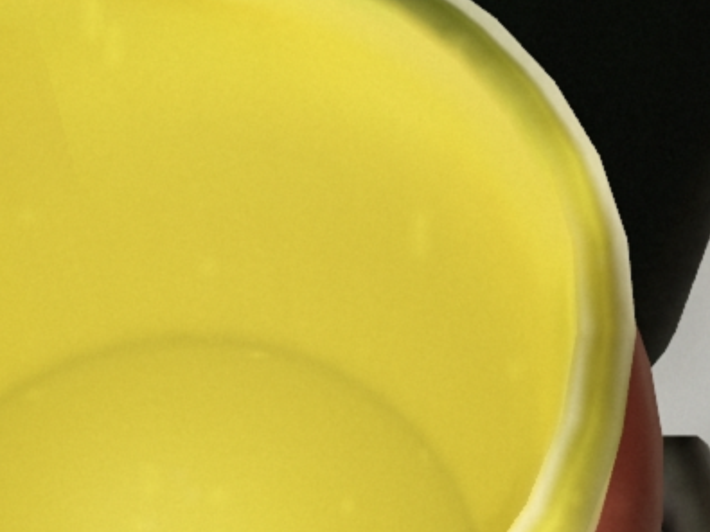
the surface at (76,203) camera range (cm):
6.3
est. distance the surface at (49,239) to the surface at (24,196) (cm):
0.4
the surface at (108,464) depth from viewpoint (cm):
7.0
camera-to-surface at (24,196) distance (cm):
6.1
